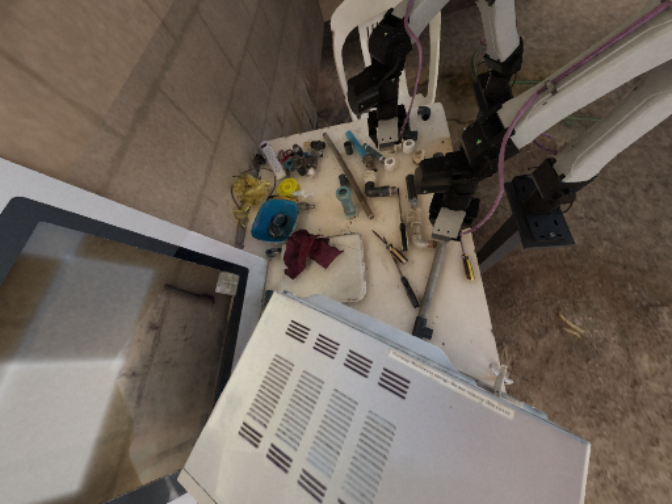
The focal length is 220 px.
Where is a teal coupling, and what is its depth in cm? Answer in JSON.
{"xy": [340, 193], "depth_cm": 66.0}
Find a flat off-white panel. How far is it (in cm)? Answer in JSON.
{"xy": [344, 277], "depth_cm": 63.3}
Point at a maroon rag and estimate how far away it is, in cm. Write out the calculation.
Position in the image: (309, 242)
Opposite edges: (286, 275), (321, 237)
Apparent size = √((321 − 286)² + (275 − 237)²) = 52 px
Physical size ≈ 16.0 cm
Depth = focal length × physical size ÷ apparent size = 220 × 16.0 ÷ 52 = 67.7 cm
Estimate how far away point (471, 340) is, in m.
0.52
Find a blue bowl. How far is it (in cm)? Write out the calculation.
Position in the image: (276, 206)
Opposite edges: (270, 242), (280, 199)
Apparent size = √((280 − 270)² + (242 − 199)²) = 44 px
Physical size ≈ 16.4 cm
Depth = focal length × physical size ÷ apparent size = 220 × 16.4 ÷ 44 = 82.0 cm
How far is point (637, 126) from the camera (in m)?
0.33
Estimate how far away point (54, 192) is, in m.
0.37
